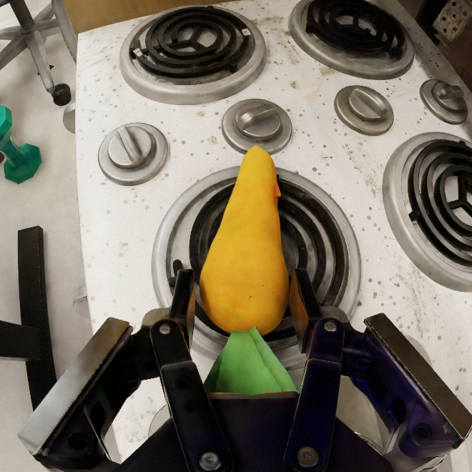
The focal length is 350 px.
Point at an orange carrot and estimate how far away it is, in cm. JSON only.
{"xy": [229, 275], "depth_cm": 15.9}
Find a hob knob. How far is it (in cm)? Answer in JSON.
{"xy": [377, 105], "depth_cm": 24.4}
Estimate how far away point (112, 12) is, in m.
0.300
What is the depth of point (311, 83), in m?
0.276
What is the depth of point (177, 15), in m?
0.292
